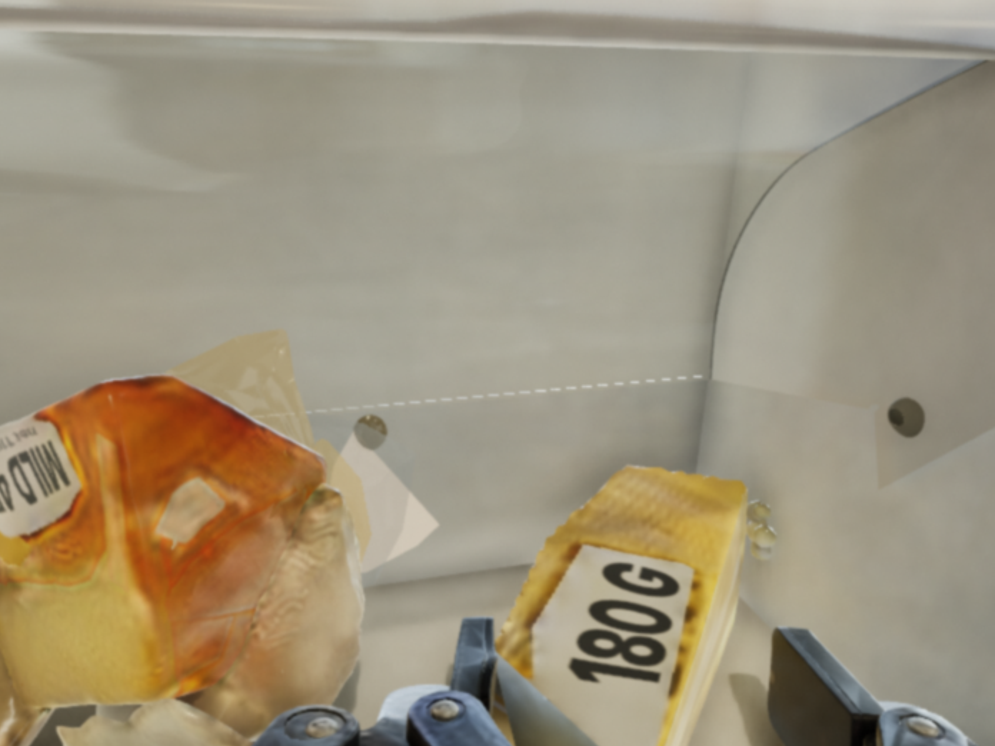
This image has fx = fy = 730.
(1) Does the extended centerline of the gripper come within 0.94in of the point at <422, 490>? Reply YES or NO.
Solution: NO
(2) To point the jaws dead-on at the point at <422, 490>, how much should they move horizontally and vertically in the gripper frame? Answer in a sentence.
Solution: Aligning the claw with the point at <422, 490> in the gripper's own frame takes 2.0in left and 1.1in up.
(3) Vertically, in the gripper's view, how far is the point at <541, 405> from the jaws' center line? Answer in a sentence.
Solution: On the wrist cam picture, the point at <541, 405> is away from where the fingers aim, vertically, by 2.0in up.
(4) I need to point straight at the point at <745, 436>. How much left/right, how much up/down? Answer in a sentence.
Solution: Aligning the claw with the point at <745, 436> in the gripper's own frame takes 1.5in right and 1.7in up.
